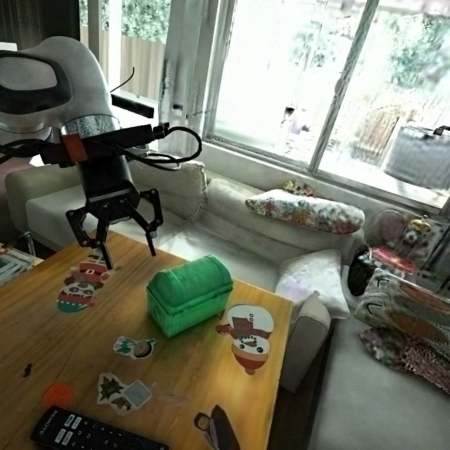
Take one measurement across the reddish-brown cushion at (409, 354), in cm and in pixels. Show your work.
Physical span ≈ 14.7 cm
Endpoints: (401, 370), (418, 340)
Apparent span = sqrt((418 - 401)^2 + (370 - 340)^2) = 34 px
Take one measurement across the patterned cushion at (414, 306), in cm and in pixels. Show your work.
Physical span ≈ 22.2 cm
Endpoints: (403, 332), (423, 287)
Apparent span = sqrt((423 - 403)^2 + (332 - 287)^2) = 49 px
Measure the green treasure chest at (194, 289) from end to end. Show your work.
Physical span ≈ 15.9 cm
Endpoints: (148, 312), (229, 272)
Apparent span = sqrt((229 - 148)^2 + (312 - 272)^2) = 90 px
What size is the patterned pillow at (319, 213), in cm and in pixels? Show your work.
Physical span ≈ 67.7 cm
Endpoints: (247, 198), (363, 223)
Apparent span = sqrt((363 - 247)^2 + (223 - 198)^2) = 119 px
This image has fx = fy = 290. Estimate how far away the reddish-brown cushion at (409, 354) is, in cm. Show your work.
Depth = focal length * physical span / apparent span = 290 * 14.7 / 34 = 125.4 cm
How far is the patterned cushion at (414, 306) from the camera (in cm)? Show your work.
Depth = focal length * physical span / apparent span = 290 * 22.2 / 49 = 131.4 cm
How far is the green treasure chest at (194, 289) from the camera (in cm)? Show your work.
Depth = focal length * physical span / apparent span = 290 * 15.9 / 90 = 51.2 cm
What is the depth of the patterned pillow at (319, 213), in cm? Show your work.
Depth = focal length * physical span / apparent span = 290 * 67.7 / 119 = 165.0 cm
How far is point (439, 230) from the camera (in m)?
1.749
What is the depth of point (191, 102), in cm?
217.2
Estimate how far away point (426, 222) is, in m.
1.710
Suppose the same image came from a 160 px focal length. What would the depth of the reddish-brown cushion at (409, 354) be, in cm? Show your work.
Depth = focal length * physical span / apparent span = 160 * 14.7 / 34 = 69.2 cm
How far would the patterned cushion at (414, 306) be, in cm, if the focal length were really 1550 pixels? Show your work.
Depth = focal length * physical span / apparent span = 1550 * 22.2 / 49 = 702.2 cm
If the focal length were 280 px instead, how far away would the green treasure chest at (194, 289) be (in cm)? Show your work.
Depth = focal length * physical span / apparent span = 280 * 15.9 / 90 = 49.5 cm
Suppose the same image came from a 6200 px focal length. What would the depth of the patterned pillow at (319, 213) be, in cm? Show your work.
Depth = focal length * physical span / apparent span = 6200 * 67.7 / 119 = 3527.2 cm
